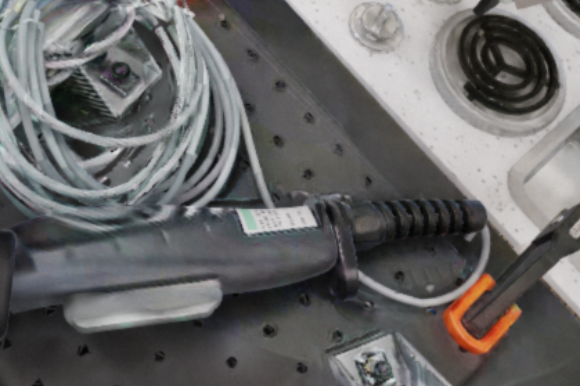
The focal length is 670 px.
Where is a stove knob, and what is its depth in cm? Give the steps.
Position in the image: (378, 26)
Opposite edges: (374, 5), (383, 41)
Span in the image = √((383 − 374)² + (41 − 5)²) = 37 px
Actual span ≈ 3.5 cm
Depth = focal length × actual span ÷ span in the image = 670 × 3.5 ÷ 37 = 63.4 cm
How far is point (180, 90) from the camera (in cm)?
33.2
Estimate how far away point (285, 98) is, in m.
0.385
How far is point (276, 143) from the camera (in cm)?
38.3
